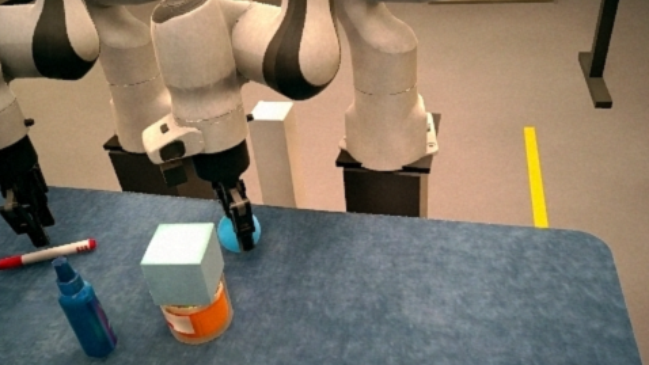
The white marker at (38,258) closer than 400 millimeters to the lens?

no

how far away is the white marker at (38,258) from the pale cube at (164,263)
(in mm)

around 346 millimeters

How much distance separates the camera from the pale cube at (164,263)? (in mm)

around 608 millimeters

whats closer to the camera pixel (136,179) or the blue spray bottle at (99,326)

the blue spray bottle at (99,326)

Find the distance between pixel (34,14) and the camera. (in mm)

around 675 millimeters

The blue spray bottle at (99,326) and the clear round container at (186,327): distance? (in mm)

around 104 millimeters

Give an estimate of the distance between pixel (34,14) and pixel (274,201). (in mm)

around 655 millimeters

